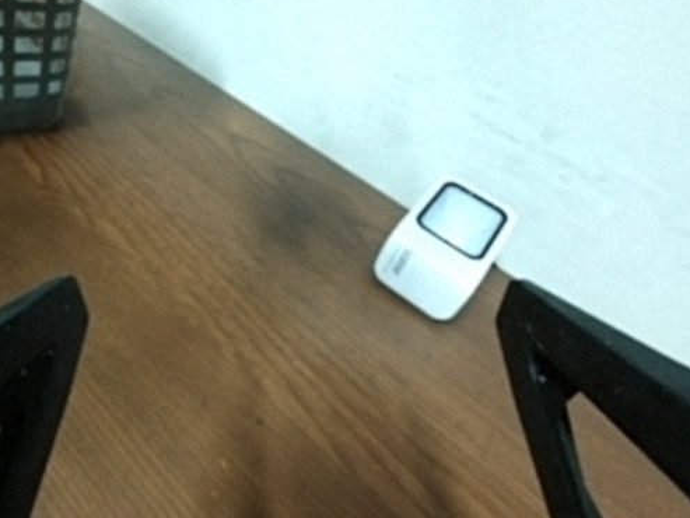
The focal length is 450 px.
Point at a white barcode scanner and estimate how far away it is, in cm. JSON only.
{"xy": [462, 231], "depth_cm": 44.1}
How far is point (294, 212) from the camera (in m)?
0.509
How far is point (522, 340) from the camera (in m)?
0.088
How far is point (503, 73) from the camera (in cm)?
49.3
